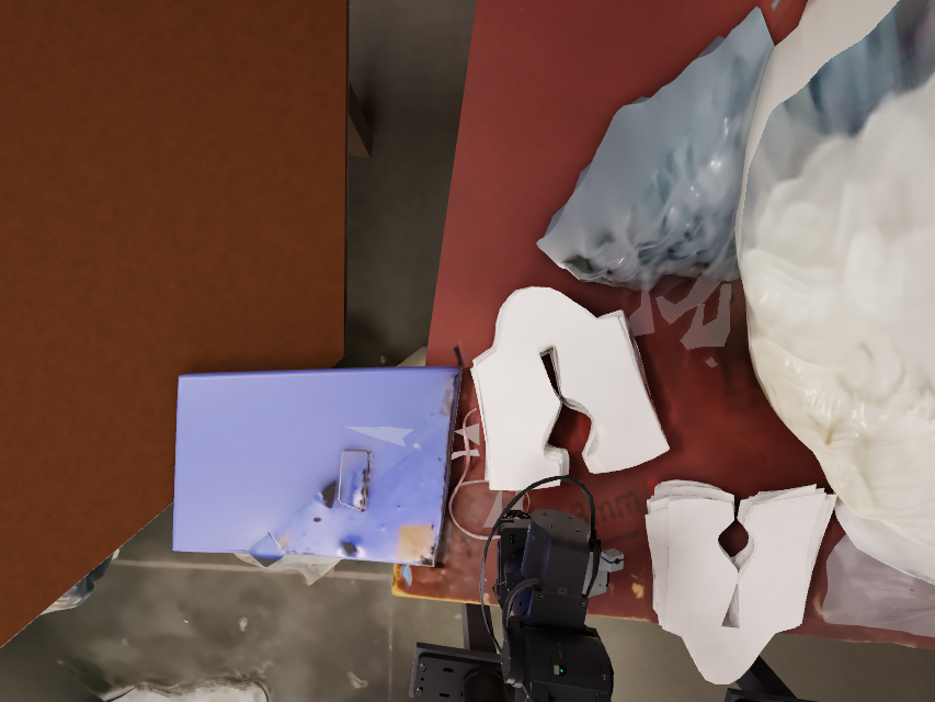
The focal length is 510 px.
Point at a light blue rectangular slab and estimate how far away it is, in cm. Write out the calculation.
Location: (277, 495)
Opposite edges: (175, 466), (450, 466)
Apparent size = 450 - 175 = 275 px
True size ≈ 38.3 cm
Depth = focal length · true size / apparent size = 510 · 38.3 / 275 = 71.0 cm
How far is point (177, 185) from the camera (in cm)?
68.2
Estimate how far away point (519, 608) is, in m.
0.495
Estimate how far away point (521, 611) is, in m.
0.487
